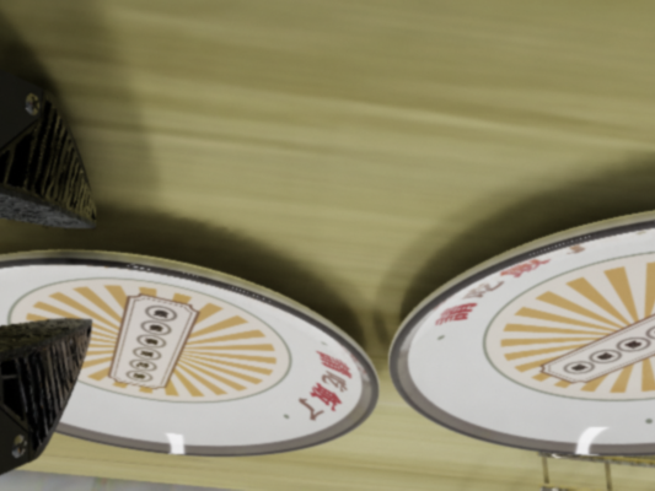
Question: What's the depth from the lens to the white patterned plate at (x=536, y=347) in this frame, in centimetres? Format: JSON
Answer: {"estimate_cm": 25.0}

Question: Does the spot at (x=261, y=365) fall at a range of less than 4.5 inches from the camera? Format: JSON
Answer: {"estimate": false}

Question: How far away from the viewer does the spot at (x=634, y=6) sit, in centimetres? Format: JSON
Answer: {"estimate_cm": 13.5}

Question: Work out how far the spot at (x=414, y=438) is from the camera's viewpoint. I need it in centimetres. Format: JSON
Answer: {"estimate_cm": 35.4}

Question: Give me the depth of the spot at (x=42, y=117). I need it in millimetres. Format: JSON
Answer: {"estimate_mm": 152}

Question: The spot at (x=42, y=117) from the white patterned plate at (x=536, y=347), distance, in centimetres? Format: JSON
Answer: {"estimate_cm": 18.6}

